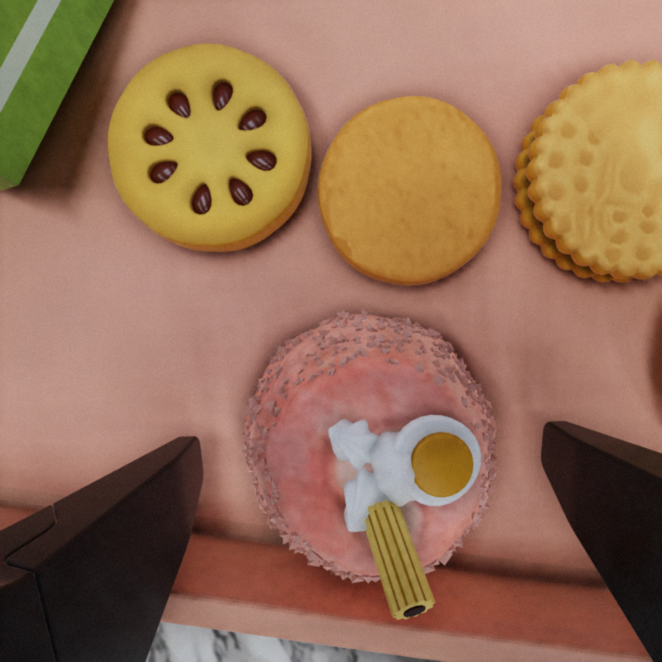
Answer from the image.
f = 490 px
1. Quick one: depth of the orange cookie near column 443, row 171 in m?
0.112 m
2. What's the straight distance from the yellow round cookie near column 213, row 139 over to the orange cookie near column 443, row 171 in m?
0.052 m
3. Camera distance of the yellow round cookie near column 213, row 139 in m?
0.108 m
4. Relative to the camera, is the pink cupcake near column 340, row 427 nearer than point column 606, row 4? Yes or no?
yes
